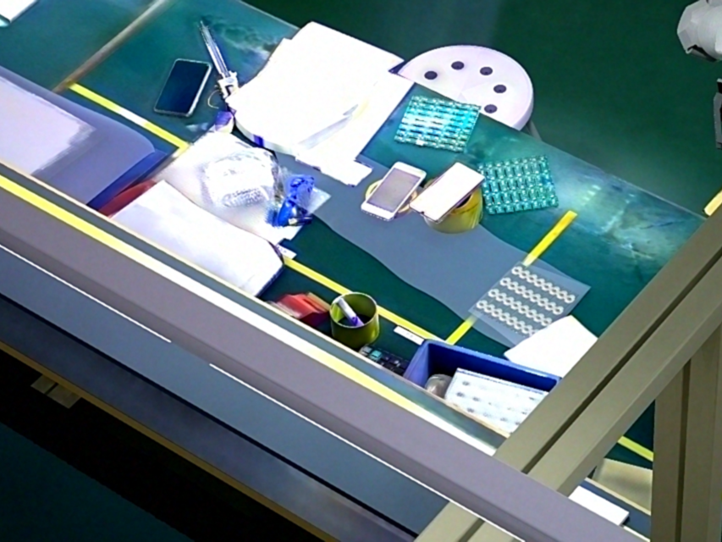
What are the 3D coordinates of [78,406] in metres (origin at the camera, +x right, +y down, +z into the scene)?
(-0.613, 0.293, 5.205)

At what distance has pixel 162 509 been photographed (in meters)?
4.014

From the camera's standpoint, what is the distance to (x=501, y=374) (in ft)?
13.498

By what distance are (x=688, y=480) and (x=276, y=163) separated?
64.21 inches

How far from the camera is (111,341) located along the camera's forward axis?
407.8 cm

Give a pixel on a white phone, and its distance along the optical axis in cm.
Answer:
(406, 178), 448.0 cm

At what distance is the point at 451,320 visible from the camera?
4.264 metres

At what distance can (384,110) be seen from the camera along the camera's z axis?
15.224 ft

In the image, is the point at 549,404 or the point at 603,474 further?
the point at 603,474

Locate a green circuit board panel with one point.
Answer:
(489, 204)

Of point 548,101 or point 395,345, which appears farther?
point 548,101

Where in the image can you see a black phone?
(188,91)

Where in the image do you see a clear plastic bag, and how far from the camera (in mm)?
[259, 175], 4514 mm

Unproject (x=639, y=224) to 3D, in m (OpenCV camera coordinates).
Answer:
(0.509, -0.084, 4.395)

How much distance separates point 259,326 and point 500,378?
42.4cm

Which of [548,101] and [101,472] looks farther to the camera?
[548,101]

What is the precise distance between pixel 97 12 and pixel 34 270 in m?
0.878

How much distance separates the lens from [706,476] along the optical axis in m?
3.083

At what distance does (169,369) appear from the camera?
158.50 inches

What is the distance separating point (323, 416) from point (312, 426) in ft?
4.710

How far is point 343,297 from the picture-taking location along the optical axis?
4.249 metres
